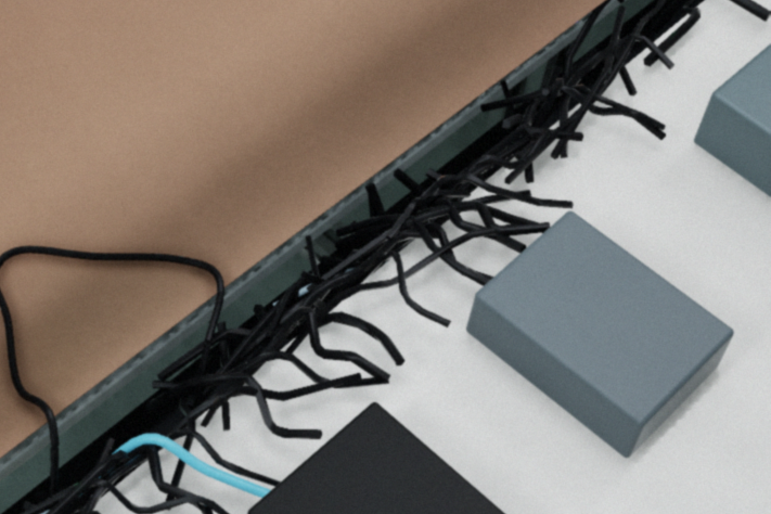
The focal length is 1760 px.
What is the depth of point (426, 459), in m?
0.94
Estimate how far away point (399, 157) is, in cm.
115.2
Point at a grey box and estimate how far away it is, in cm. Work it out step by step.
Position in the image: (643, 347)
Edges: (511, 260), (686, 399)
Apparent span = √((686 - 511)² + (399 - 260)²) = 223 px
Physical span ≈ 12.5 cm
Depth = focal length × physical span / apparent span = 1760 × 12.5 / 223 = 98.7 cm
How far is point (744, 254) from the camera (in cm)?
108.7
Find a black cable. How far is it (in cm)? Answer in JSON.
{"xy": [206, 345], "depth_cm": 101.0}
